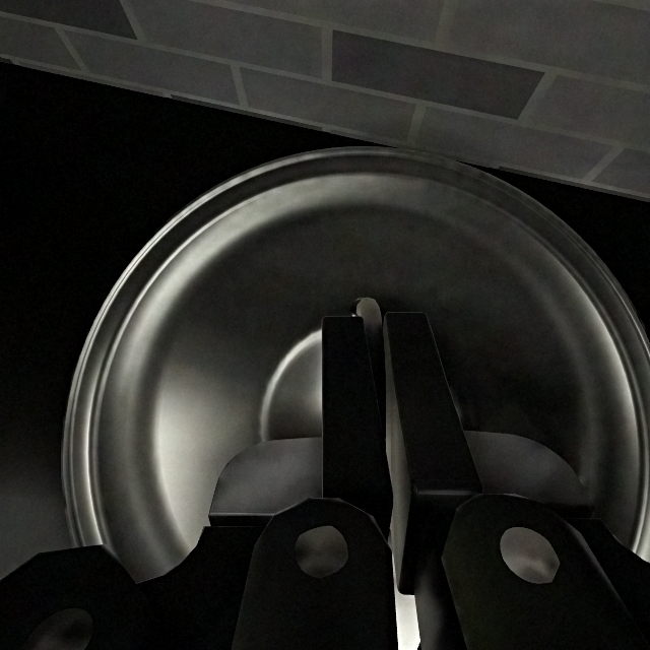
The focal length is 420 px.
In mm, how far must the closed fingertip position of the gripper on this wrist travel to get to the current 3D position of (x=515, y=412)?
34

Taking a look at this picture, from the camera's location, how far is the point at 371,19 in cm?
8.2

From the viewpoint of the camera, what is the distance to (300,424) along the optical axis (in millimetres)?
90

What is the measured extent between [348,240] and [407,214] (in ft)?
0.048

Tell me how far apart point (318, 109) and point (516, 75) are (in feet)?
0.151

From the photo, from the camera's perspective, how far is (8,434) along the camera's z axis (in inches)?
3.68

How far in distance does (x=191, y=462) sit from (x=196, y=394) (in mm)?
14

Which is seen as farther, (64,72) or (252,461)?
(64,72)

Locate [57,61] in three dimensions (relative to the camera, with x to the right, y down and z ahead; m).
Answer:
(-0.073, -0.072, 0.115)

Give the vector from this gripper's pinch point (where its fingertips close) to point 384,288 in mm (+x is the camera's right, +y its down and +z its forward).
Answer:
(5, -14, 13)

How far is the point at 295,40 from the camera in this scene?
90mm

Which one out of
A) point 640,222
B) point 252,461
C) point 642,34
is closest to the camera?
point 252,461

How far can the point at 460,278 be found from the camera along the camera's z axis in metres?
0.093

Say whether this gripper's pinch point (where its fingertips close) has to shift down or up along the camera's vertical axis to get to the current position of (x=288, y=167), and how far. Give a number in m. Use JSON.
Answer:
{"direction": "up", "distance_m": 0.041}

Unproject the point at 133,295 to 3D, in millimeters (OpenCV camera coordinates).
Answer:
(-40, -6, 89)

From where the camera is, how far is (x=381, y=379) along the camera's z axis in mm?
69

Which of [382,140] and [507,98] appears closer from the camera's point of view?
[507,98]

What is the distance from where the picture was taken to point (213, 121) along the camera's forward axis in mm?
116

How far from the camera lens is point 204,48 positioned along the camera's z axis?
98mm

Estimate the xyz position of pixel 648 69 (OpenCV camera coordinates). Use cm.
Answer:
(5.9, -4.7, 7.7)

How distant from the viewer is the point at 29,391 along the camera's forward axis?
9.6 centimetres

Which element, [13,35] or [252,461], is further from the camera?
[13,35]

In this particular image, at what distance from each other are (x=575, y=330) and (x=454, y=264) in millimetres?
29

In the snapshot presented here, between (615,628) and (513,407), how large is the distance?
6.1 centimetres

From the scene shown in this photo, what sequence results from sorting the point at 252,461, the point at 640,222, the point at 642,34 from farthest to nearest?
the point at 640,222, the point at 642,34, the point at 252,461

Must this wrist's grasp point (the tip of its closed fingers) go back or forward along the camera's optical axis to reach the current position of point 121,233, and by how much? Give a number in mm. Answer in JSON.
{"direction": "forward", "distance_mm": 28}

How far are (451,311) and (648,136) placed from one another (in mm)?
56
